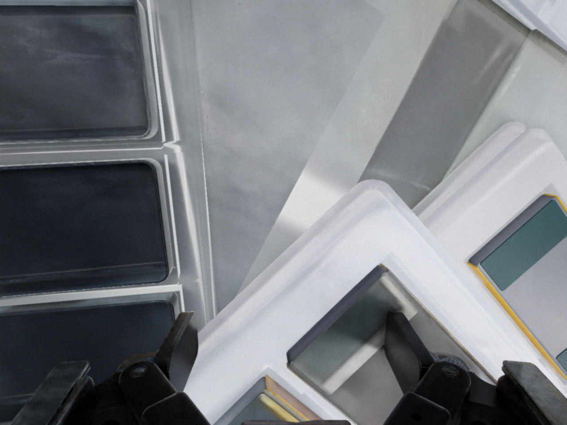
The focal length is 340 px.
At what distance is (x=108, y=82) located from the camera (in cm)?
18.0

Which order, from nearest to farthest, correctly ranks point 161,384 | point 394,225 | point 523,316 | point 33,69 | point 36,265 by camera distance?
point 161,384
point 394,225
point 33,69
point 36,265
point 523,316

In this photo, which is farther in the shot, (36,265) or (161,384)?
(36,265)

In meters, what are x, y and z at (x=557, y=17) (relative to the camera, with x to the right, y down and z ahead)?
(0.304, -0.216, 0.376)

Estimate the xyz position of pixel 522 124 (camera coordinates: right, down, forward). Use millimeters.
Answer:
(154, -56, 218)

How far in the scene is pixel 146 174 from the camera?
19.2 centimetres

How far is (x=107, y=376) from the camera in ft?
0.71

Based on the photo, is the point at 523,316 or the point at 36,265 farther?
the point at 523,316

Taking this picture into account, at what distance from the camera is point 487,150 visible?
0.22 metres

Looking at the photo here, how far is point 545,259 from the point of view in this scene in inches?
8.24

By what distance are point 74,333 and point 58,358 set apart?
20mm

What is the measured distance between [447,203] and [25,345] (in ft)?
0.89

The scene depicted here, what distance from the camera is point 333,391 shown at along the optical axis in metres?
0.16

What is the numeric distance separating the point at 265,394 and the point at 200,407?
1.19 inches

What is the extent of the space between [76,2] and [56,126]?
6.2 centimetres

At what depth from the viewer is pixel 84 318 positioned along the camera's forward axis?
0.21m

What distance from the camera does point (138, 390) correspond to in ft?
0.33

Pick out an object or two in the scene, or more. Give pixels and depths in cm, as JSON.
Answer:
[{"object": "black rectangular panel", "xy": [102, 232], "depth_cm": 19.6}]
